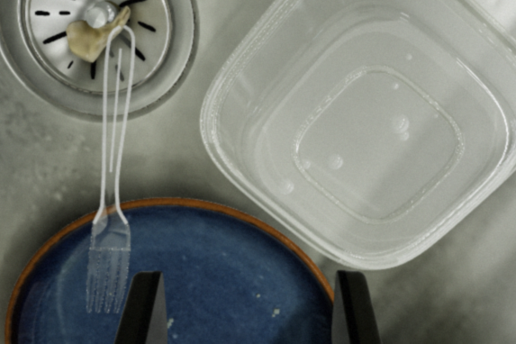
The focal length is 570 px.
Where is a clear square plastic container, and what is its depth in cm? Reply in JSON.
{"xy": [362, 67], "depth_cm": 26.4}
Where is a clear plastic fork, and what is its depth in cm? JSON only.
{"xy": [108, 242], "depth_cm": 32.7}
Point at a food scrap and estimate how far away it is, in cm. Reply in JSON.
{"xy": [89, 40], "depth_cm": 34.7}
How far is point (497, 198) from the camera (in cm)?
33.7
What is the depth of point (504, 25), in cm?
30.8
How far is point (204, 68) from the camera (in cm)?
33.4
